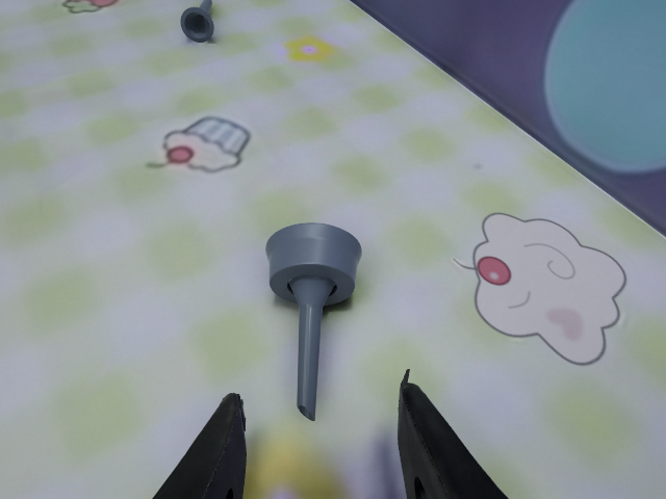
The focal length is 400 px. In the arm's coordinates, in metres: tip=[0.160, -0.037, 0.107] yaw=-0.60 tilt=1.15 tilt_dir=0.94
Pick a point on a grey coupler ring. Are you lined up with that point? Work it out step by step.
Grey coupler ring: at (312, 254)
Going straight down, the gripper lands at: (315, 433)
Gap right in the image ≈ -0.002 m
Gap up in the image ≈ 0.049 m
Image right, in the arm's axes = (cos(yaw), sin(yaw)) = (cos(-0.60), sin(-0.60)) = (0.825, -0.565)
Image up, in the arm's axes = (-sin(yaw), cos(yaw)) = (0.565, 0.825)
Move = gap right · image right + gap up · image up = -0.002 · (0.825, -0.565) + 0.049 · (0.565, 0.825) = (0.026, 0.042) m
Target = tip + move = (0.160, -0.037) + (0.026, 0.042) = (0.186, 0.005) m
Distance to move = √(0.026² + 0.042²) = 0.049 m
Lined up (within 0.02 m)? 0.049 ≥ 0.02, so no
